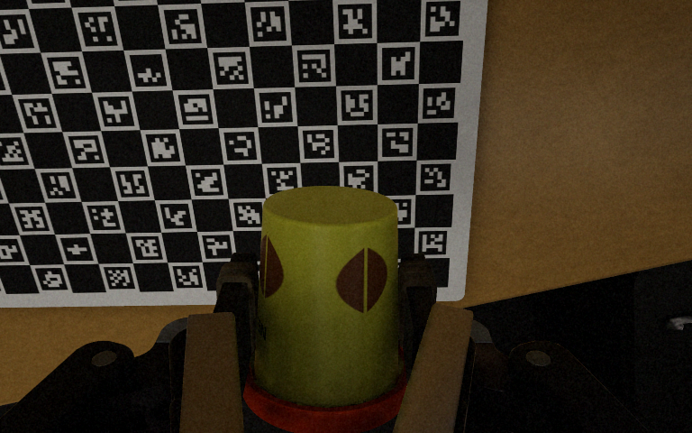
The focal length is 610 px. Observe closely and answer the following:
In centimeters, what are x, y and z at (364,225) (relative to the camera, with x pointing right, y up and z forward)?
(0.5, -0.2, 14.9)

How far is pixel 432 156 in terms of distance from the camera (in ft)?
1.029

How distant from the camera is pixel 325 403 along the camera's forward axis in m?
0.159

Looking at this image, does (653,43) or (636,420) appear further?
(653,43)

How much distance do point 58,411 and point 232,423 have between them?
0.125 ft

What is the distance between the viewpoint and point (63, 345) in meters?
0.391

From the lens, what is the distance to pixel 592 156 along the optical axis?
1.050 ft

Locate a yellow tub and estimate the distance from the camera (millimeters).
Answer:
(304,293), 152 millimeters

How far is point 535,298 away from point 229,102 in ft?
3.943

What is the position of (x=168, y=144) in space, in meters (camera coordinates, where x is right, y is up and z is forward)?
(-0.091, 0.037, 0.313)

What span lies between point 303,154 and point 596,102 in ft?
0.493

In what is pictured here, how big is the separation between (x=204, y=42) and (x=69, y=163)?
100 mm

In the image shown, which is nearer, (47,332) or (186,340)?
(186,340)

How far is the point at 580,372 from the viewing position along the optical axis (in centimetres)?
12.6

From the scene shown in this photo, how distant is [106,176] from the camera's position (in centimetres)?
32.3

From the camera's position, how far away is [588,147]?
31.8 cm

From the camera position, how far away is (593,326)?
1358 mm

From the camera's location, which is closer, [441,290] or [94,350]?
[94,350]
